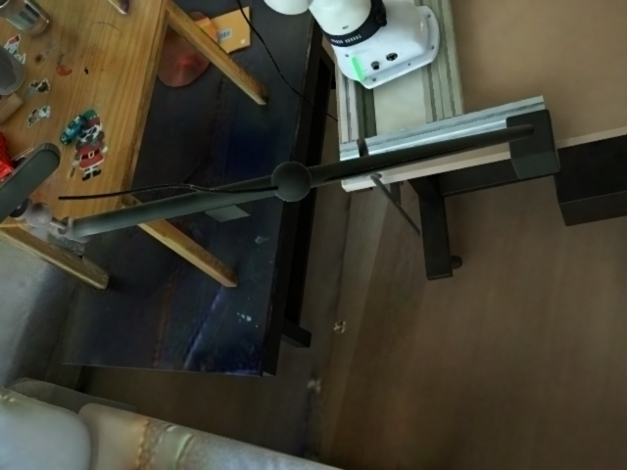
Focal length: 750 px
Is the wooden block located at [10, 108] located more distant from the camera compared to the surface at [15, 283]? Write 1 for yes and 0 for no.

0

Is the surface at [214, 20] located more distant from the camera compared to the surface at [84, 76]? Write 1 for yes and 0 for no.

1

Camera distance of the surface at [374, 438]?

2.05 m

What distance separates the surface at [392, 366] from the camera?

2.10 m

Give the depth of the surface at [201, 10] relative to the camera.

2.32 m

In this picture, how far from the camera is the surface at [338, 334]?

2.20 m

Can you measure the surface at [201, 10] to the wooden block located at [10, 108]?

0.84 m

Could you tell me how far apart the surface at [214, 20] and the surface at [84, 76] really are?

0.75 m

